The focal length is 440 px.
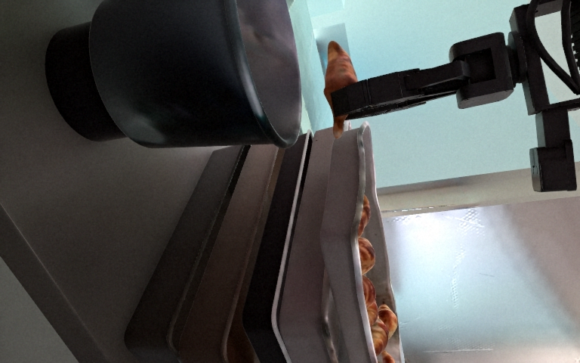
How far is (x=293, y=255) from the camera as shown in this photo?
1.806ft

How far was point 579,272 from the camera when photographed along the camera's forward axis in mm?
1280

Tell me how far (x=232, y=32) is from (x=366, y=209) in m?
0.327

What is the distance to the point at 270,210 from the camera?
653 millimetres

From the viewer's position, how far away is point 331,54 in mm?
487

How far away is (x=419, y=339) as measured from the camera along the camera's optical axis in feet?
4.950

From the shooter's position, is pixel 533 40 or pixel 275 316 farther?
pixel 275 316

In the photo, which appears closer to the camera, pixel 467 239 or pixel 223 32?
pixel 223 32

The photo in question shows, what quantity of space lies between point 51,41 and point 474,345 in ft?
4.983

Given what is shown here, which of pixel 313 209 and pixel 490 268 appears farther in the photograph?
pixel 490 268

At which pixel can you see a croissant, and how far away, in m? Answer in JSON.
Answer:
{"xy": [336, 75], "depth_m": 0.466}

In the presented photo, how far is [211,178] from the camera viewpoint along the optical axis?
735mm

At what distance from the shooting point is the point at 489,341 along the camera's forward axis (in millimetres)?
1467

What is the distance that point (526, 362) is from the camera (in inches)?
58.88

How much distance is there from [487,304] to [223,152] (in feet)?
3.426

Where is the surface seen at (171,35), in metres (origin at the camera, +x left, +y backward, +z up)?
(0.103, -0.382, 0.127)

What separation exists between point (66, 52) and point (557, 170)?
0.487 metres

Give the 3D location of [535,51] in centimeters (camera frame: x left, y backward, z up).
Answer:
(-22.5, -40.4, 11.9)
